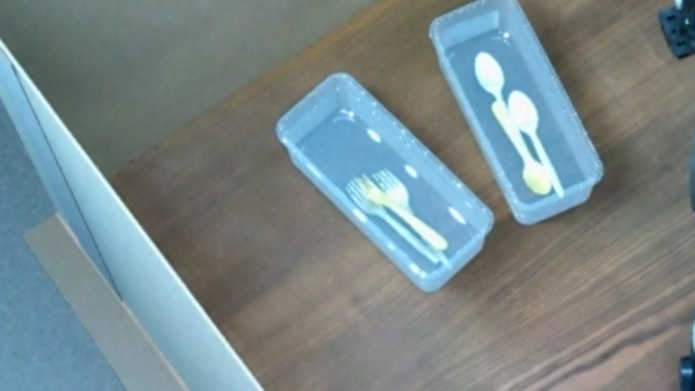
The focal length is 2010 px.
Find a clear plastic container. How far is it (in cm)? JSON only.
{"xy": [337, 135], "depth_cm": 285.8}
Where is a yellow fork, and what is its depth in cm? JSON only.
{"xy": [378, 199], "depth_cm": 280.6}
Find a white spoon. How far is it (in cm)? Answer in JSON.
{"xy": [486, 63], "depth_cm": 290.2}
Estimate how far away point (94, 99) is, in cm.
262.1
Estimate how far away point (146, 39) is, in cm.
258.7
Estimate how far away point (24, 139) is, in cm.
252.7
